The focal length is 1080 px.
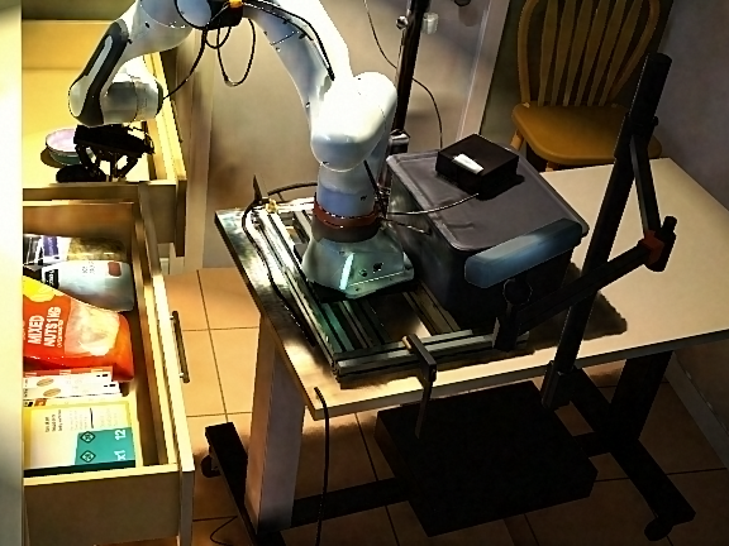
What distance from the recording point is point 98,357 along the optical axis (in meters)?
1.873

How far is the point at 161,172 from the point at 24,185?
31.9 centimetres

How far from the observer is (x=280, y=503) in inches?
95.13

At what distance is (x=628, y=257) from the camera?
1.374 meters

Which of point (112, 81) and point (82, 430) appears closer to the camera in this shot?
point (82, 430)

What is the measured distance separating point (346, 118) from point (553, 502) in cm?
125.8

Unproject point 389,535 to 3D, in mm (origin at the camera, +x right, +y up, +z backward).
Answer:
(61, -647, -2663)

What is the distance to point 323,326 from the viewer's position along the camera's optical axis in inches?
78.55

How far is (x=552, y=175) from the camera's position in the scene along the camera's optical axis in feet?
8.609

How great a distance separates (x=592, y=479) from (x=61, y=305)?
1.377 metres

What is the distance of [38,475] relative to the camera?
1.602m

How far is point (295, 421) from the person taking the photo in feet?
7.443

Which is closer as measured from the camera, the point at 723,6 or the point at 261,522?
the point at 261,522

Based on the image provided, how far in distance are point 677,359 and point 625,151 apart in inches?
66.37

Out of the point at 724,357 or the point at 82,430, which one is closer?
the point at 82,430

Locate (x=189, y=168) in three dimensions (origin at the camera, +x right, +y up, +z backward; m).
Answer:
(-0.511, 0.304, -3.154)

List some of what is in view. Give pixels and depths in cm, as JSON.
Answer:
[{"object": "small black box", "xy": [485, 168], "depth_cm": 212.1}, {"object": "slim white carton", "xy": [52, 381], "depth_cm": 178.9}, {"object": "wooden chair", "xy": [575, 140], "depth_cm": 306.7}]

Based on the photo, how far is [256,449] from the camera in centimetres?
235.6
